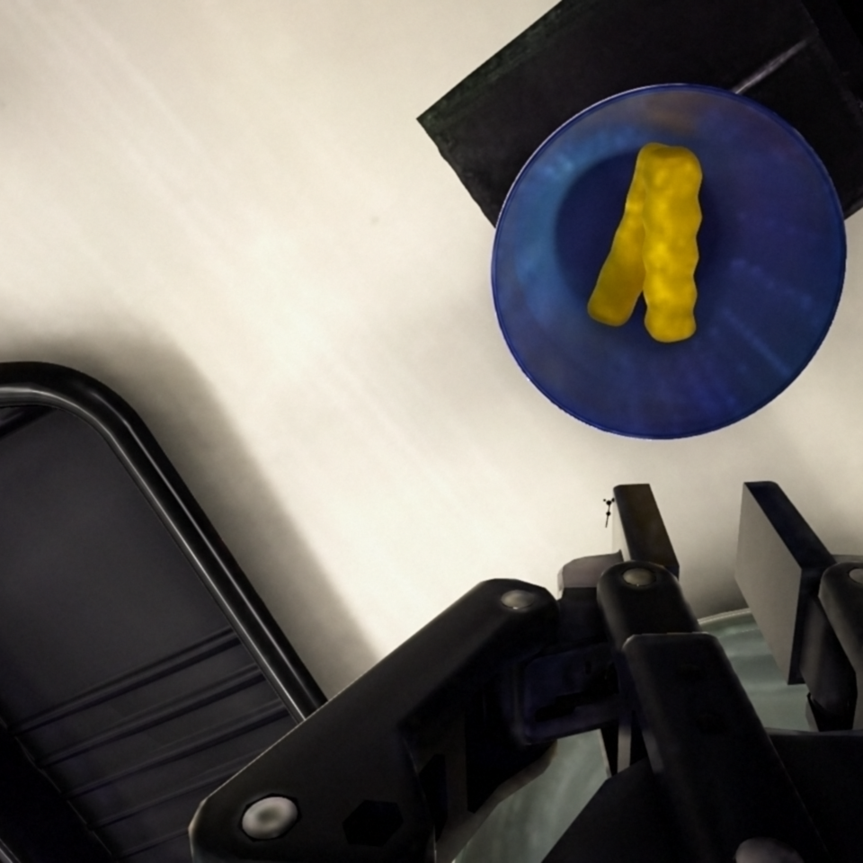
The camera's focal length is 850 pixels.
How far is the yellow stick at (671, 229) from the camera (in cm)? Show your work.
True size: about 5.2 cm
Endpoints: (671, 146), (671, 341)
Apparent size = 341 - 146 = 195 px
Distance from the camera = focal length * true size / apparent size = 850 * 5.2 / 195 = 22.7 cm
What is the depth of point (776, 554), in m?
0.14
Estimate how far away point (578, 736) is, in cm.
31.6
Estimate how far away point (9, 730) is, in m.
0.33
